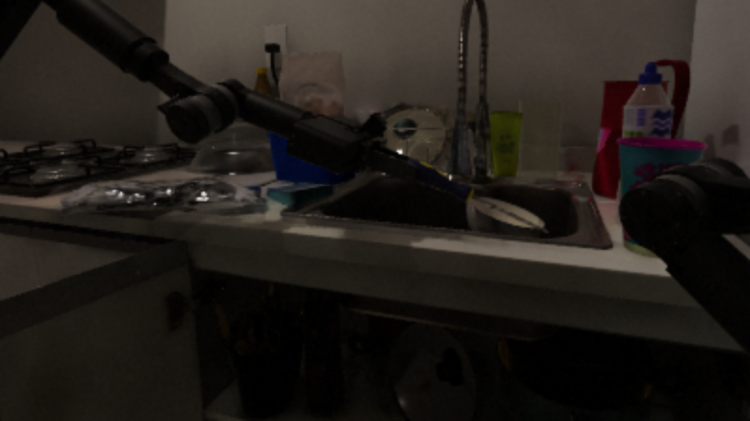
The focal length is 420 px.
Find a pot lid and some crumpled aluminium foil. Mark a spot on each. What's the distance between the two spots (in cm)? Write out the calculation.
Pot lid: pixel (427, 352), depth ≈ 69.9 cm
Crumpled aluminium foil: pixel (170, 196), depth ≈ 68.7 cm
Offset across the image ≈ 49.7 cm
Depth offset = 69.9 - 68.7 = 1.2 cm
Distance = √(offset across the image² + depth offset²) = √(49.7² + 1.2²) = 49.7 cm
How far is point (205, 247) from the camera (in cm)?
65.4
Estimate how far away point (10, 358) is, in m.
0.47
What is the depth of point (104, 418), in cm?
56.5
